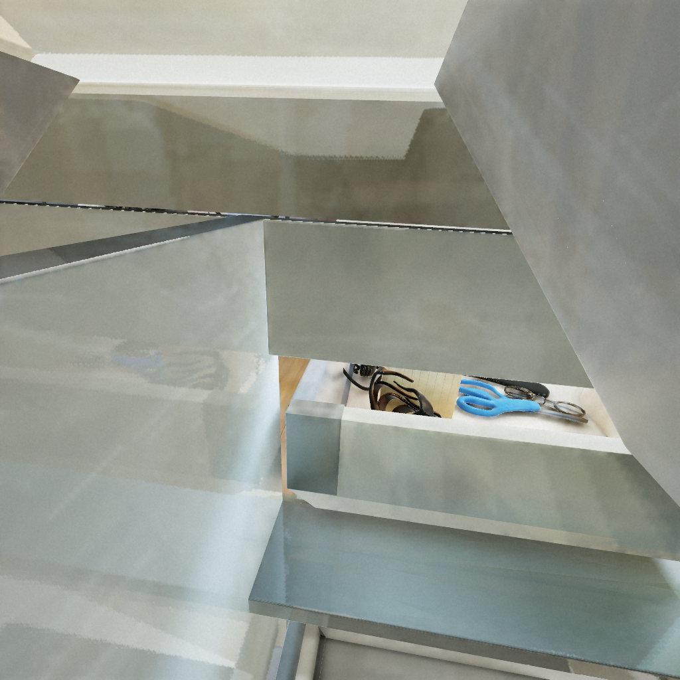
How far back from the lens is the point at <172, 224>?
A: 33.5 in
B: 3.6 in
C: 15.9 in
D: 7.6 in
D
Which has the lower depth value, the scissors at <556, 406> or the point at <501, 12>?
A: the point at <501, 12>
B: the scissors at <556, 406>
A
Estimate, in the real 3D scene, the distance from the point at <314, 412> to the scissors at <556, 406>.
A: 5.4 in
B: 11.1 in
B
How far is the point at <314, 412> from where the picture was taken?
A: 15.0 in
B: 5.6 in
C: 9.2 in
C
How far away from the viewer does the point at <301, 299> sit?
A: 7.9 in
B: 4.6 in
A
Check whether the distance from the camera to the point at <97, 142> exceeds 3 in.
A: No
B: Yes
B
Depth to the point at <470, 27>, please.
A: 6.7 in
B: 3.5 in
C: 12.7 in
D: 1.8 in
B
